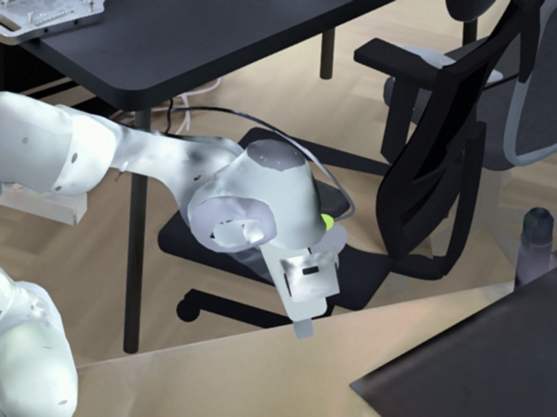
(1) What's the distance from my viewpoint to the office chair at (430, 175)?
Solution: 14.0 feet
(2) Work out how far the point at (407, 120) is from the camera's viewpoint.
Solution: 15.4 feet
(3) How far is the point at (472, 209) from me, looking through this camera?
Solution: 14.6 feet
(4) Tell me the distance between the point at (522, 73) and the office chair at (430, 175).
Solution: 0.9 feet
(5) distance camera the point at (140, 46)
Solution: 14.6 feet
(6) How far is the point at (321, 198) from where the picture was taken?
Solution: 13.8 feet
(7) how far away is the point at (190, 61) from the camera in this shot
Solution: 14.5 feet
